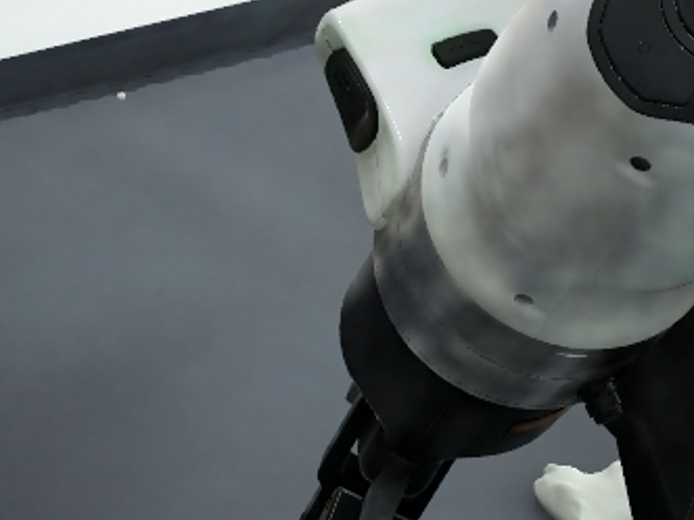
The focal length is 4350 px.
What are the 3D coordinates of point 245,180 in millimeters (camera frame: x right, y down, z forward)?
(-41, -32, 1759)

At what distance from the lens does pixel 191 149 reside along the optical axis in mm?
1768

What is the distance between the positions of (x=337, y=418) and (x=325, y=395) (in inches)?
0.62

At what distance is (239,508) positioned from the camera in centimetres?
152.5

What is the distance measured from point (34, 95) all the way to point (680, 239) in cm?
66.6

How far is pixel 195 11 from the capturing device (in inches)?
75.00

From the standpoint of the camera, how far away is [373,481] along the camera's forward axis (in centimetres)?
130.5

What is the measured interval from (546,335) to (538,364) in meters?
0.02

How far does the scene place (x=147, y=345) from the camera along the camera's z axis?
5.280 ft

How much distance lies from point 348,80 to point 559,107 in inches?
5.65

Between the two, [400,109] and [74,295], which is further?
[74,295]

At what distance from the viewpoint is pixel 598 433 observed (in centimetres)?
166.3

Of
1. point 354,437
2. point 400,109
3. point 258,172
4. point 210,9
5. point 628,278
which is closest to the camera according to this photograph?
point 628,278

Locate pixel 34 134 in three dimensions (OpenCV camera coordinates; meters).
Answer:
(-0.125, -0.050, 1.737)

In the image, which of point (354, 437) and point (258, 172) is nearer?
point (354, 437)

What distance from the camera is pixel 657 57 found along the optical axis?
1.10 meters

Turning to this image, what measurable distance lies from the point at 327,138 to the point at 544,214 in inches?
26.81

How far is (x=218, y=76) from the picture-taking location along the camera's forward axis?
1845 mm

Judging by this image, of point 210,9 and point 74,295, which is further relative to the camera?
point 210,9

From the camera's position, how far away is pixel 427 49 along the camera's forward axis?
1.24 metres

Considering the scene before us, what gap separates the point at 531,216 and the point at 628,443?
0.417 feet

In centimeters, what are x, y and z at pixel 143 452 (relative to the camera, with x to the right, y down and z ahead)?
(-7.2, 6.8, 153.8)

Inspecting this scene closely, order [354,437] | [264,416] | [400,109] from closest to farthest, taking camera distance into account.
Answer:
[400,109], [354,437], [264,416]
